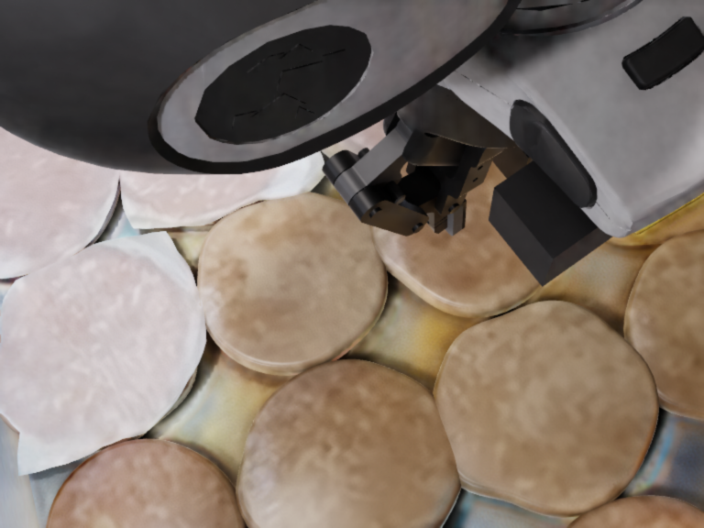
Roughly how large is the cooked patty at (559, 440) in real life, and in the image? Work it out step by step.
Physical size: about 10.1 cm
Opposite edges: (519, 308), (582, 514)
Size in the image = sqrt((582 - 519)^2 + (514 - 308)^2) = 215 px
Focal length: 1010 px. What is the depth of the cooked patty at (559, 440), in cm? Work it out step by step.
Depth = focal length * physical size / size in the image = 1010 * 10.1 / 215 = 47.4 cm
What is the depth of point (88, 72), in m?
0.154
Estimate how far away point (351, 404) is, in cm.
47.8
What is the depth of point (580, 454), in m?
0.458
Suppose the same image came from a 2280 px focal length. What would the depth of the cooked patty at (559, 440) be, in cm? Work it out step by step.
Depth = focal length * physical size / size in the image = 2280 * 10.1 / 215 = 107.1 cm
